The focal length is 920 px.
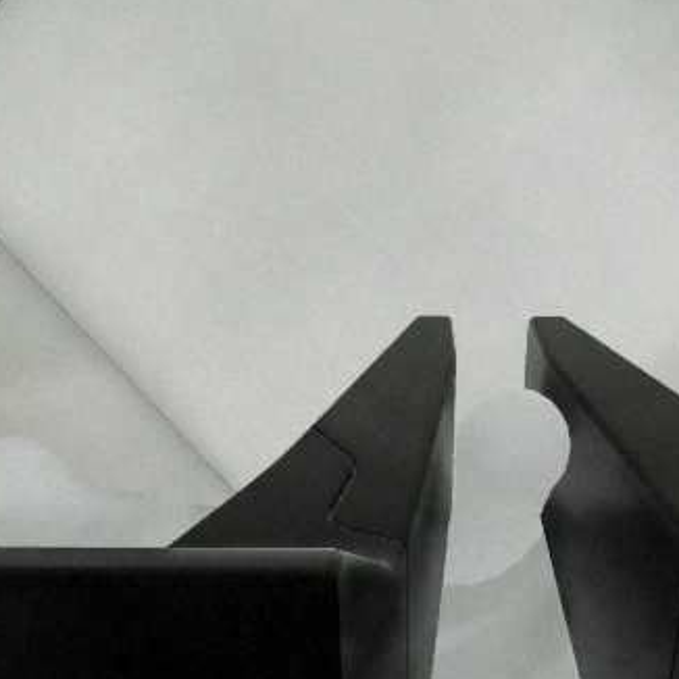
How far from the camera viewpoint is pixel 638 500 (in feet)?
0.23

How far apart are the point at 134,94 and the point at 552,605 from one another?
0.27 metres

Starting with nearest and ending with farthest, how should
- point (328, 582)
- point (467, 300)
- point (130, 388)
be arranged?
point (328, 582), point (467, 300), point (130, 388)

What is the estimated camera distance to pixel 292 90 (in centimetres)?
32.0

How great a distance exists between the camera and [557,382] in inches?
3.53

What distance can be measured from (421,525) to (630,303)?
0.27 m

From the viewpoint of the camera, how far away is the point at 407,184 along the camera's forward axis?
0.32m

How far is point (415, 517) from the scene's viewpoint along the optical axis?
0.214ft

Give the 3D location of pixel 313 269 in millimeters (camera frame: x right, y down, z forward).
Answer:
(-9, -26, 344)

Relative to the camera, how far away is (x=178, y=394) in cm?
37.8

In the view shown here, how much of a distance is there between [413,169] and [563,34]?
6.8 centimetres

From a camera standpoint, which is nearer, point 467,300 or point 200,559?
point 200,559

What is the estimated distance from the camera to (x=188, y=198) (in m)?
0.34

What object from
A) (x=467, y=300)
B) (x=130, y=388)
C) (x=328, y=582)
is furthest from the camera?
(x=130, y=388)

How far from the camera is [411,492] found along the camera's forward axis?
0.220ft

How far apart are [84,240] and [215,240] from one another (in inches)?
2.08

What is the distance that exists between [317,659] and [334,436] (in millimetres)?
37

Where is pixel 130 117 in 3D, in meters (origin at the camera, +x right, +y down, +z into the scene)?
(-0.075, -0.081, 0.337)

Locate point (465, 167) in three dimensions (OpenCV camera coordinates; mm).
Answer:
(44, -60, 317)

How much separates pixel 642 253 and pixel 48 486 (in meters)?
0.24

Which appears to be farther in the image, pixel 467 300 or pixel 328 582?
pixel 467 300

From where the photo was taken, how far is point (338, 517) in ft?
0.21
